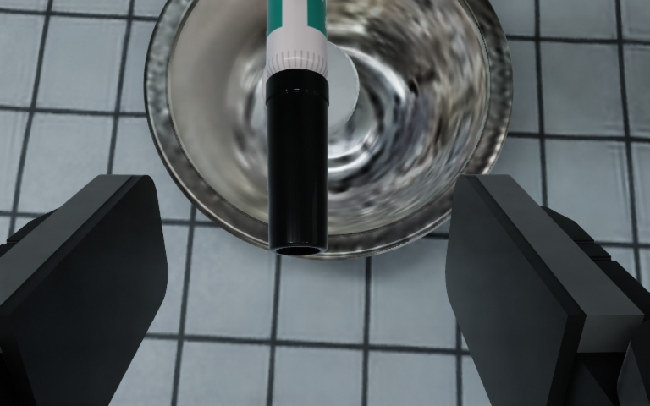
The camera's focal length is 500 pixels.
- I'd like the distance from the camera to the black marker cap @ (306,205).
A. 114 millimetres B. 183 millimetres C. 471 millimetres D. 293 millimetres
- A
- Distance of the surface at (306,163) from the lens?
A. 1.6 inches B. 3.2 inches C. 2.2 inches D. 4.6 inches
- D
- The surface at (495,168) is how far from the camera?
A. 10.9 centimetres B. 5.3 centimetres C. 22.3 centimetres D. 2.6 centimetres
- C
